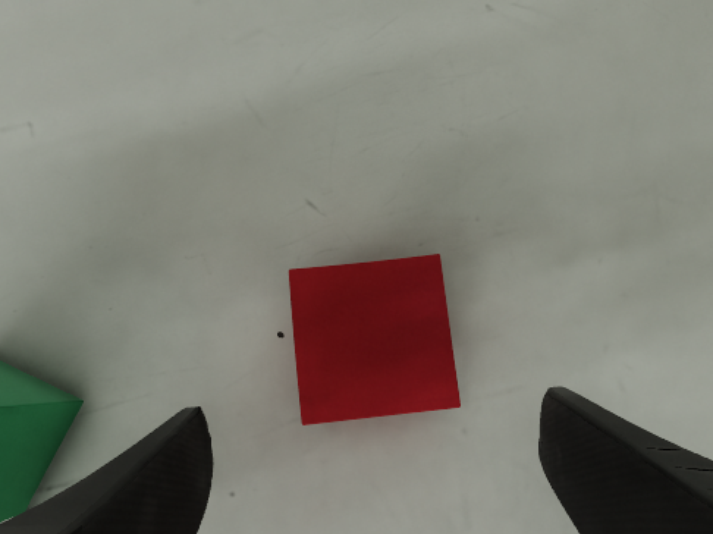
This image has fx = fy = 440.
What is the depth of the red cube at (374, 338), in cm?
14.0
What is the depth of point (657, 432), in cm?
18.4
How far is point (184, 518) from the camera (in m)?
0.100
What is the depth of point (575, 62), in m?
0.207
